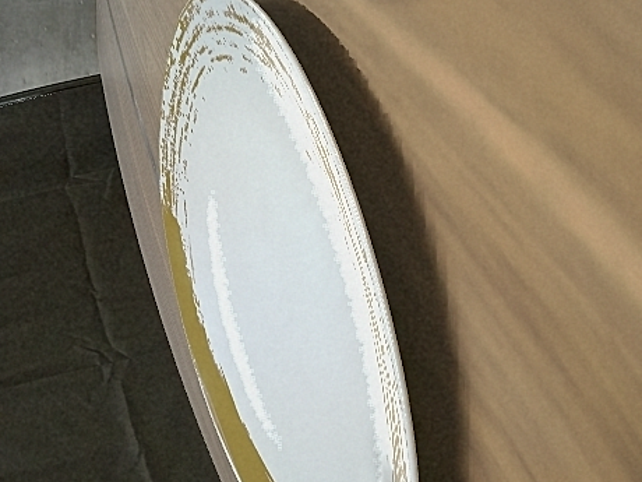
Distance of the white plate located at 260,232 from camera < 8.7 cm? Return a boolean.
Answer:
false
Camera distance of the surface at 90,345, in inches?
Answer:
It's about 24.0 in away.
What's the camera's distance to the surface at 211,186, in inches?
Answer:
I'd estimate 10.1 in.
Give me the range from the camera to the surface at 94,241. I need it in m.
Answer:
Estimated at 0.744 m.
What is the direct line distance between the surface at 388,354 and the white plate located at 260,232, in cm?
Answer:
Estimated: 11.1 cm.
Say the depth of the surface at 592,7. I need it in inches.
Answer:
Roughly 2.4 in.
